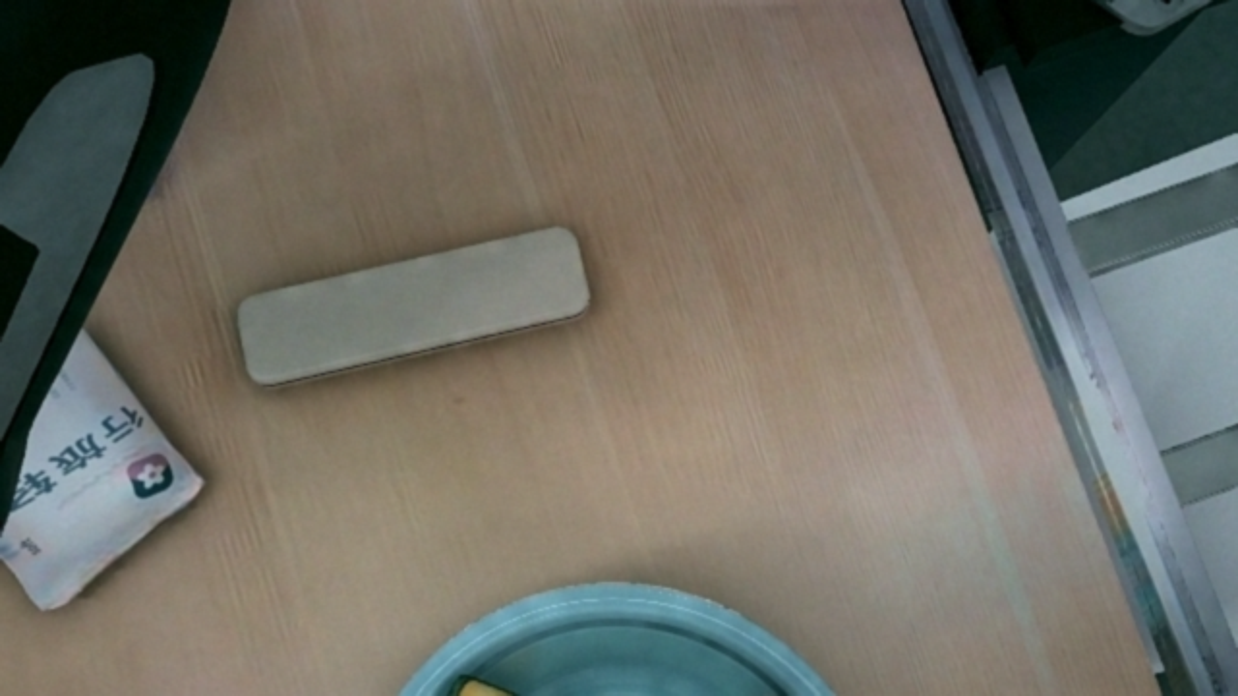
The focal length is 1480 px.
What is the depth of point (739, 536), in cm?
72.1
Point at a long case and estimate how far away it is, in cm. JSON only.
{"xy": [322, 331], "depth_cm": 72.0}
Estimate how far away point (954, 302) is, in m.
0.741
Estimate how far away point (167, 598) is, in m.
0.716
